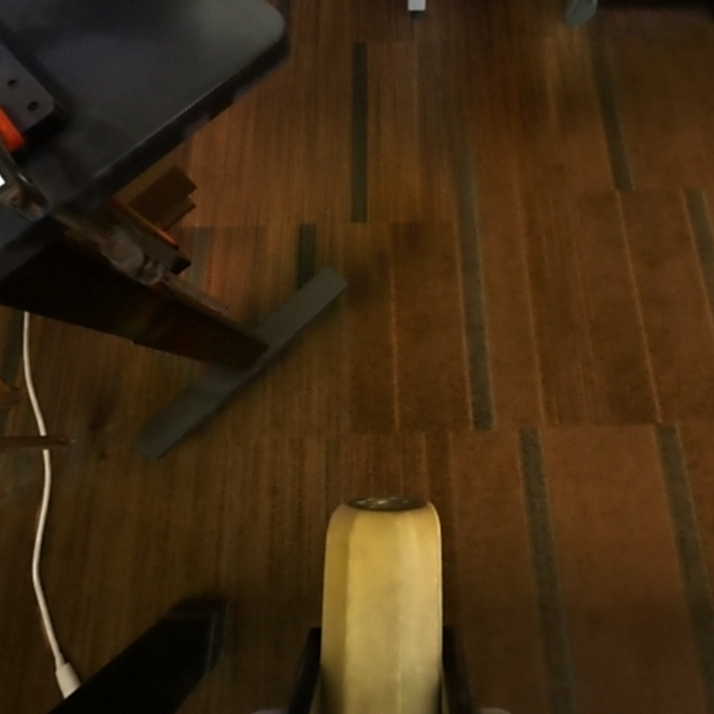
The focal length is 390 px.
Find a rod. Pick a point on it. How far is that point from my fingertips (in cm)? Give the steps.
Where the fingertips would meet: pixel (384, 651), depth: about 13.0 cm
Rod: pixel (369, 611), depth: about 10.5 cm
Forward = object depth - fingertip depth = 10.5 - 13.0 = -2.5 cm
Right of the fingertips: about -0.3 cm
Down from the fingertips: about -3.1 cm
Total distance = sqrt(forward^2 + right^2 + down^2) = sqrt((-2.5)^2 + (-0.3)^2 + (-3.1)^2) = 4.0 cm
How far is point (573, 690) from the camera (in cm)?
80.1
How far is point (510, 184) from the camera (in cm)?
107.5
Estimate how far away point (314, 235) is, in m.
1.045
